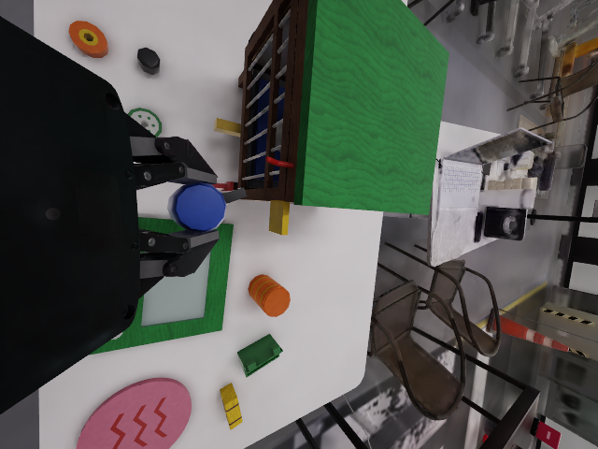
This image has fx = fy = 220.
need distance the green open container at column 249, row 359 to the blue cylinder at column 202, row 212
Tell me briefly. Best guess: 30.2 cm.
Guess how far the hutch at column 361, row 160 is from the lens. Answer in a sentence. Its depth is about 18.7 cm.
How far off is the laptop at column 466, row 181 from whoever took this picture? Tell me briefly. Maybe 98.1 cm.
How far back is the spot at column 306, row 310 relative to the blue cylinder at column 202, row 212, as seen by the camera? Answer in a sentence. The spot at column 306, row 310 is 31.1 cm farther back.
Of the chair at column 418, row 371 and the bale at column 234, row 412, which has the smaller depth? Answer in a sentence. The bale is closest.
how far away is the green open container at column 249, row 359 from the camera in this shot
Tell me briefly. 34.6 cm or so.
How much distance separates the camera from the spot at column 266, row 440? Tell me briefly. 141.2 cm, roughly.
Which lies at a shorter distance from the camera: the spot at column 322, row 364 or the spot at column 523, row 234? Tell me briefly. Looks like the spot at column 322, row 364.
